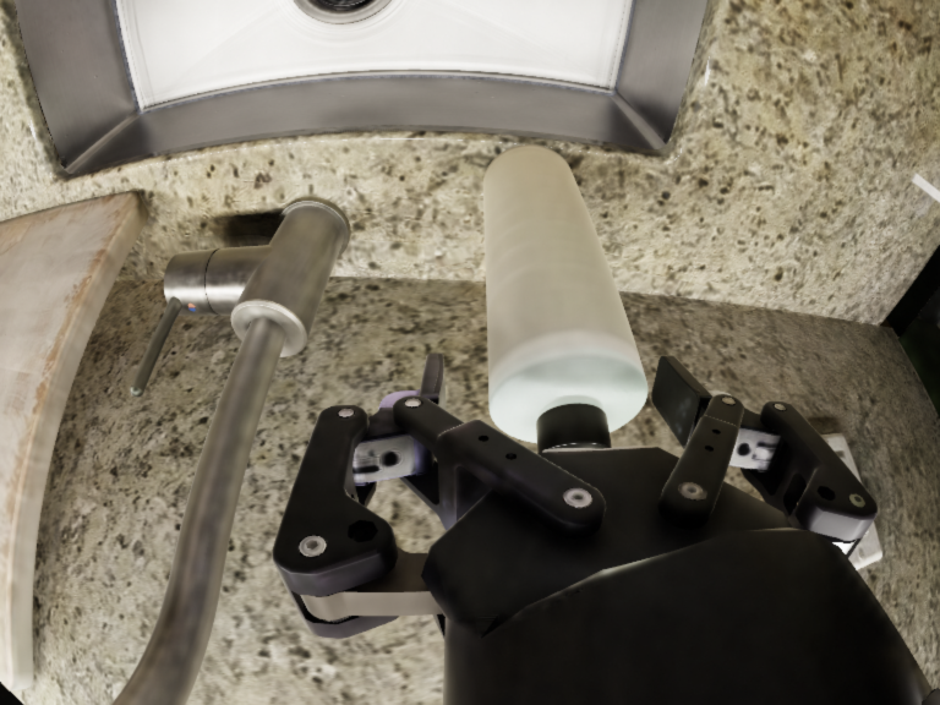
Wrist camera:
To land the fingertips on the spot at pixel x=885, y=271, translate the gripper forty-two centimetres right, four centimetres up and fourteen centimetres forward.
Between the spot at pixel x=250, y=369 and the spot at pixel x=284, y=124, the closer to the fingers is the spot at pixel x=250, y=369.
